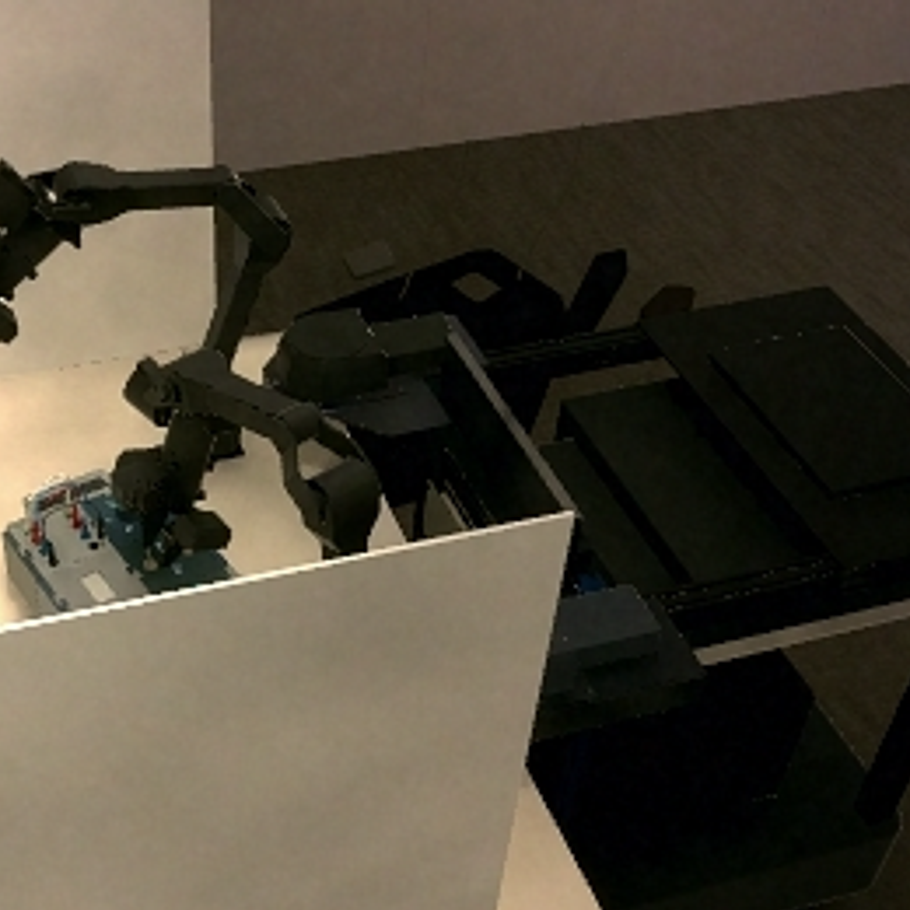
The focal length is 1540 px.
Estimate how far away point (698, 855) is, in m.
2.312
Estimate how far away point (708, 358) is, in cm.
218.2
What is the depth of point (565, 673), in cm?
172.3
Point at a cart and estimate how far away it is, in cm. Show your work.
Position in the image: (750, 820)
Opposite edges: (615, 329), (845, 895)
Size in the image = √((845 - 615)² + (895 - 329)²) = 611 px
Physical size ≈ 97.1 cm
Depth = focal length × physical size / size in the image = 1540 × 97.1 / 611 = 244.7 cm
